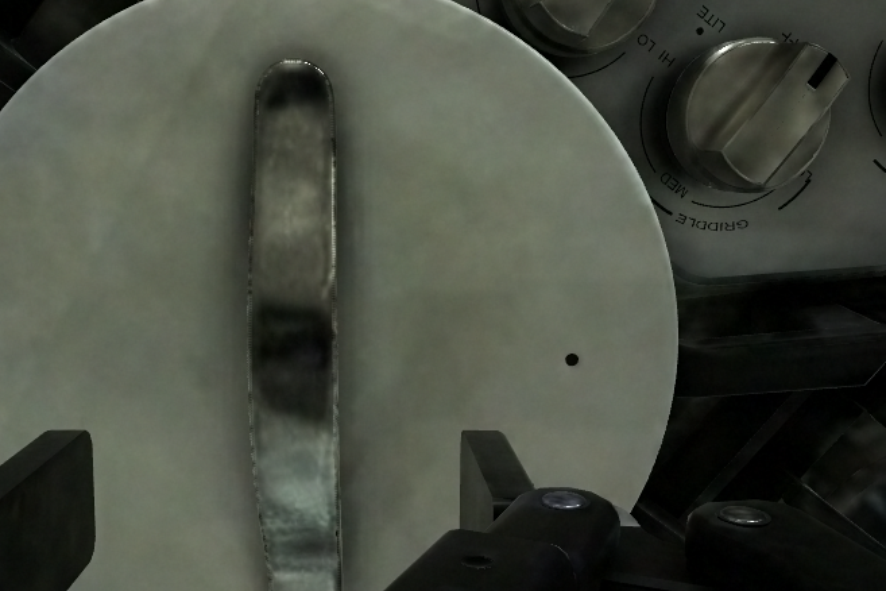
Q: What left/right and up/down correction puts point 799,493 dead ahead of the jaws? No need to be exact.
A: 0.14 m right, then 0.04 m down
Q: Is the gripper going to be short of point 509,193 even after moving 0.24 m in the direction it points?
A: No
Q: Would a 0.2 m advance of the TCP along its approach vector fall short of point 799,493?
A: No
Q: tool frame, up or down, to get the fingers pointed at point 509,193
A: Up
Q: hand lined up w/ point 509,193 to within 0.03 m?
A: No
